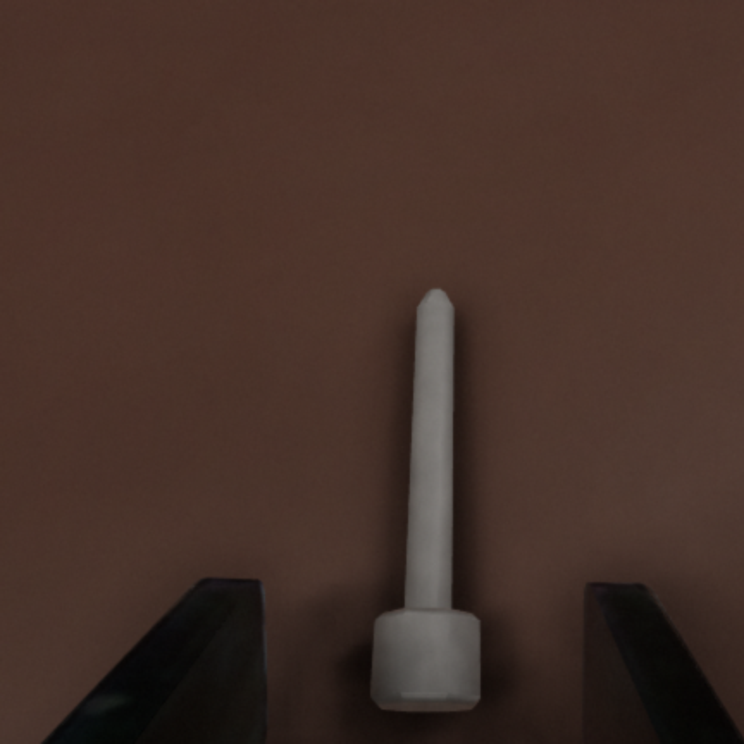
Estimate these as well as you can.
Operator: left/right + up/down from the gripper axis to pixel (460, 4)
Robot: 0 centimetres right; 11 centimetres up
Operator: From the jaws, how far left or right is pixel (181, 462)?
Robot: 4 centimetres left
Operator: How much should the hand move in the plane at right angles to the fingers to point right at pixel (641, 81)?
Robot: 4 centimetres right; 9 centimetres up
Operator: How much further along its pointing direction must the tool tip go to reach the level of pixel (181, 462)?
Robot: Approximately 3 centimetres
Operator: What is the up/down distance the TCP must travel in the tool frame to align with pixel (181, 462)?
Robot: 2 centimetres up
Operator: How far in front of the end effector tip, along its axis, is pixel (641, 81)?
Robot: Approximately 7 centimetres
